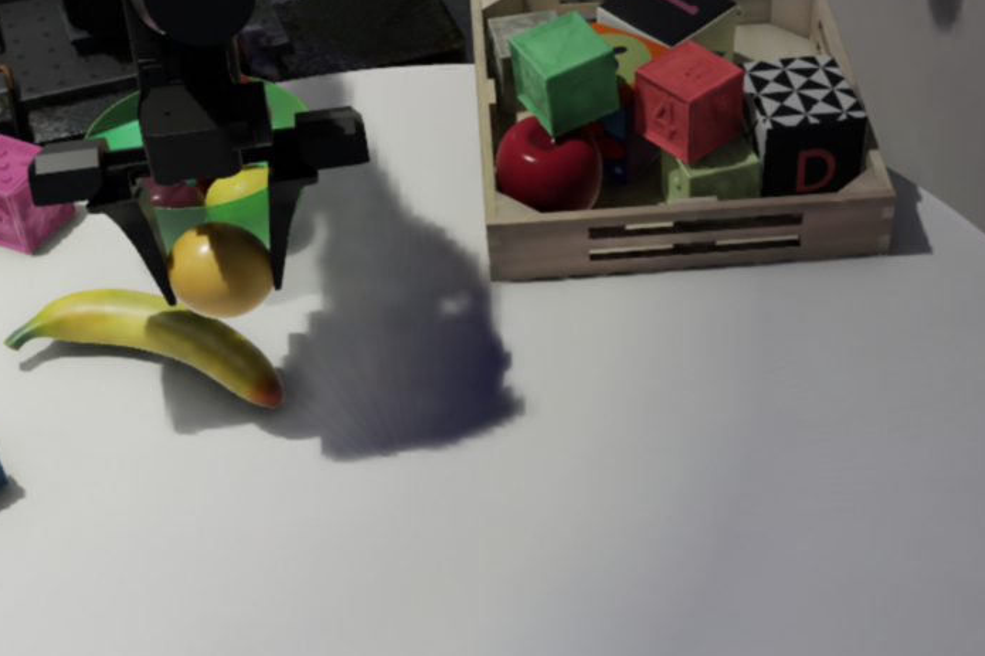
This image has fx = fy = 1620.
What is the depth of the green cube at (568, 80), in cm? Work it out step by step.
Real size ≈ 7.4 cm
Endpoints: (544, 23), (586, 123)
Apparent size = √((586 - 544)² + (123 - 23)²) = 108 px
Distance = focal length · real size / apparent size = 1620 · 7.4 / 108 = 111.0 cm
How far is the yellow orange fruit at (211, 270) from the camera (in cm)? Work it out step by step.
Real size ≈ 5.8 cm
Endpoints: (168, 275), (270, 264)
Apparent size = √((270 - 168)² + (275 - 264)²) = 103 px
Distance = focal length · real size / apparent size = 1620 · 5.8 / 103 = 91.2 cm
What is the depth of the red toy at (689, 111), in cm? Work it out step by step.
Real size ≈ 9.1 cm
Endpoints: (689, 39), (689, 164)
Apparent size = 164 - 39 = 125 px
Distance = focal length · real size / apparent size = 1620 · 9.1 / 125 = 117.9 cm
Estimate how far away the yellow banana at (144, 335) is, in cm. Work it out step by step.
Real size ≈ 15.9 cm
Endpoints: (38, 312), (271, 364)
Apparent size = √((271 - 38)² + (364 - 312)²) = 239 px
Distance = focal length · real size / apparent size = 1620 · 15.9 / 239 = 107.8 cm
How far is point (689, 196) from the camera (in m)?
1.13
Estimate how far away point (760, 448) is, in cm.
101.6
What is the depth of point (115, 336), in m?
1.04
